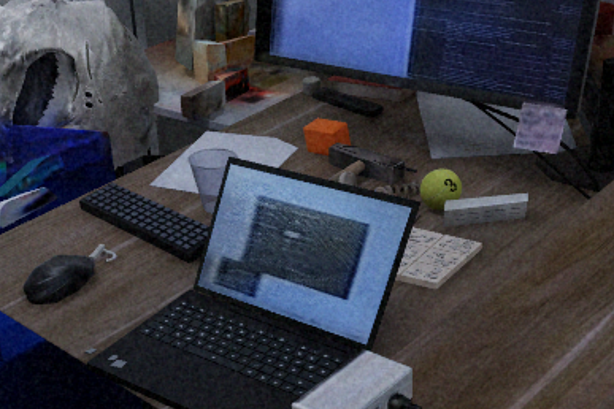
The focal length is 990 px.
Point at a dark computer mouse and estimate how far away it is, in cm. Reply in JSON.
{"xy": [59, 268], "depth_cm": 153.6}
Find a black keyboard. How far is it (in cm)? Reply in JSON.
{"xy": [154, 216], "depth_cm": 169.1}
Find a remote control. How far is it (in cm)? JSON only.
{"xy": [362, 110], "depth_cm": 205.7}
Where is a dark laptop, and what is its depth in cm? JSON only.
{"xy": [200, 355], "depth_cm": 134.4}
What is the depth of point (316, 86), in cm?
217.2
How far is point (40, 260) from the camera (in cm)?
164.2
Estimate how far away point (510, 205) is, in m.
1.61
